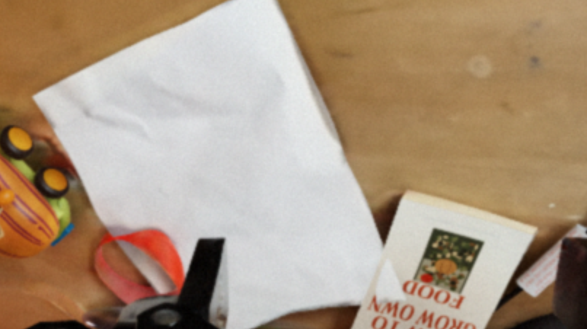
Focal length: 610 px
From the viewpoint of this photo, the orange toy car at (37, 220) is 489mm away.
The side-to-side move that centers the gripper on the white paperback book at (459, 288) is 124mm to the right.
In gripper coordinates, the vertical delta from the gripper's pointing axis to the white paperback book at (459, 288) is 167mm down.
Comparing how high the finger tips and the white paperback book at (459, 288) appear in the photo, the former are higher.
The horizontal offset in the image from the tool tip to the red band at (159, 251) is 127mm to the left.
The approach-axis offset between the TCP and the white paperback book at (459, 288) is 292mm.
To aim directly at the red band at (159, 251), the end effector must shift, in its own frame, down.
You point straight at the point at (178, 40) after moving 97mm to the left and 32mm up.
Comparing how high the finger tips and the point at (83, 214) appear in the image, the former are lower.
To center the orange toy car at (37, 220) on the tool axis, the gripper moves 219mm to the left and 109mm down.
